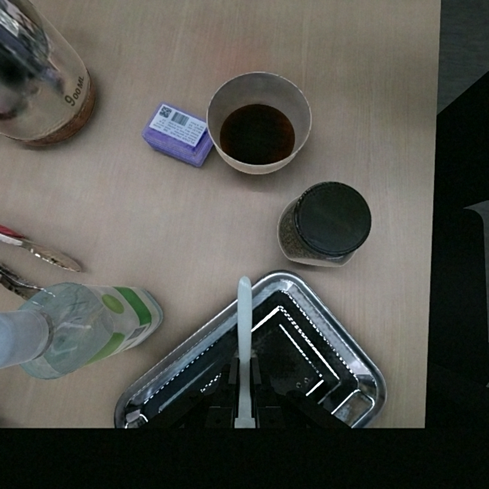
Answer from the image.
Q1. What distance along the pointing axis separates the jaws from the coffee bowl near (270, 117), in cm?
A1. 10.7cm

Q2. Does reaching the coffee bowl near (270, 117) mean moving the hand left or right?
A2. Right

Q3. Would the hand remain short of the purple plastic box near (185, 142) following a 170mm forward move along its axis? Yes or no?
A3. No

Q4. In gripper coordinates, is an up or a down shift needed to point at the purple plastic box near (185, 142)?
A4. Up

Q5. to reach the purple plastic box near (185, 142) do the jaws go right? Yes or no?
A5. No

